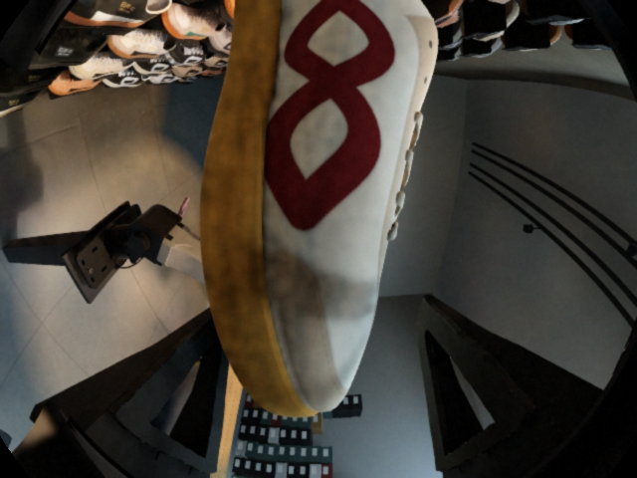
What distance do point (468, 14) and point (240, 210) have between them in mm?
894

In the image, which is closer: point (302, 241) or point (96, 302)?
point (302, 241)

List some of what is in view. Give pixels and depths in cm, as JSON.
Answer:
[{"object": "white sneaker", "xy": [284, 298], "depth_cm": 6.2}]

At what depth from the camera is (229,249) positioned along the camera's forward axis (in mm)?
60

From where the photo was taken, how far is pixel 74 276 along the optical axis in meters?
0.29

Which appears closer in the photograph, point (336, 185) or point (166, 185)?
point (336, 185)

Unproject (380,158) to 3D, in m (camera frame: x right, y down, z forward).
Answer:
(0.018, -0.023, 0.071)

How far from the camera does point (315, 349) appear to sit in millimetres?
65

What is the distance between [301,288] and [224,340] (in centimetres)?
2.6

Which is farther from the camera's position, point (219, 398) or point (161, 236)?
point (161, 236)

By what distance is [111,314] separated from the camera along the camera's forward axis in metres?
0.94

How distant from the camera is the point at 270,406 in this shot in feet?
0.23

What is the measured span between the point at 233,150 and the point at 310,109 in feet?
0.08

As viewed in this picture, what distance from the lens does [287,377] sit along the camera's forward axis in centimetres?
6.6

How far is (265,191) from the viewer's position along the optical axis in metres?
0.06

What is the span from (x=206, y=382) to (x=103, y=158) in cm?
136.9

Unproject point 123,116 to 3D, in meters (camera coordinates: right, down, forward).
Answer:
(-1.049, -0.663, 1.002)

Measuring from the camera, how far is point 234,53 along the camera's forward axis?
75 mm
